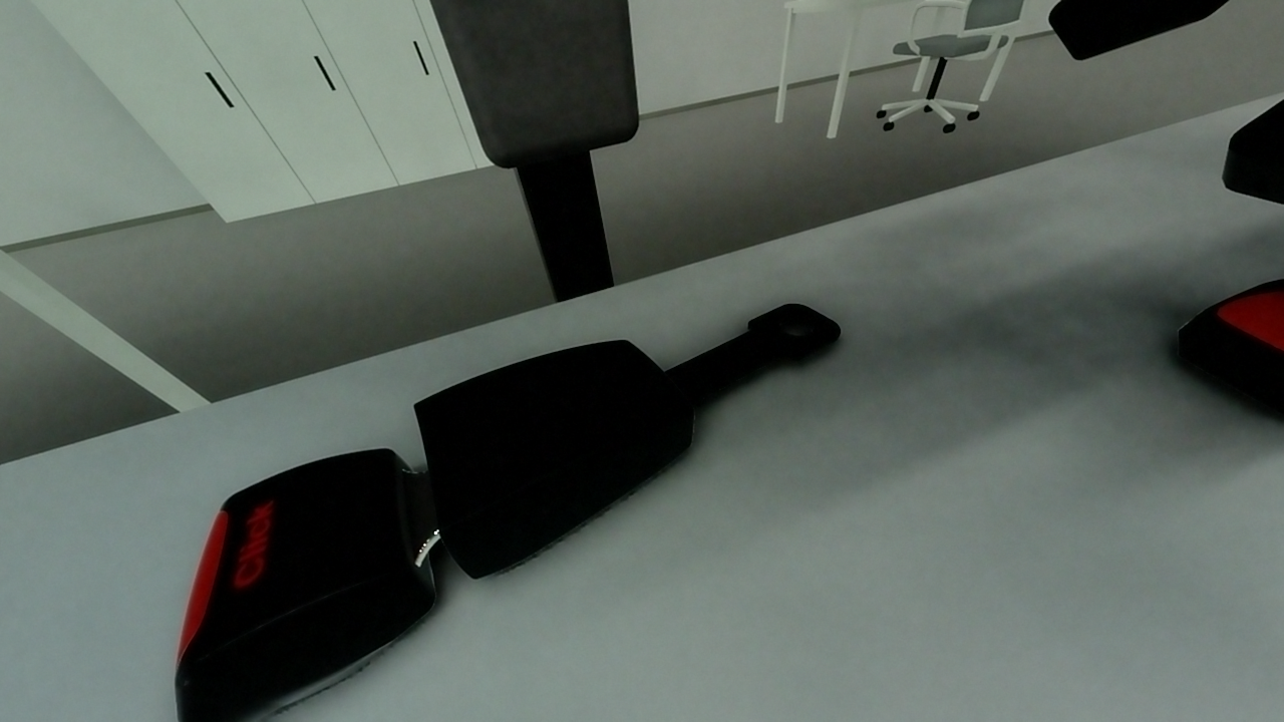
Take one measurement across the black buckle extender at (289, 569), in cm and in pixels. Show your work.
Actual size ≈ 5.4 cm
Edges: (249, 485), (342, 678)
Size in the image = √((342 - 249)² + (678 - 485)²) = 214 px
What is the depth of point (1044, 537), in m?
0.10
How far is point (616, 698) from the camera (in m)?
0.09
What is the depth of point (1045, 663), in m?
0.08
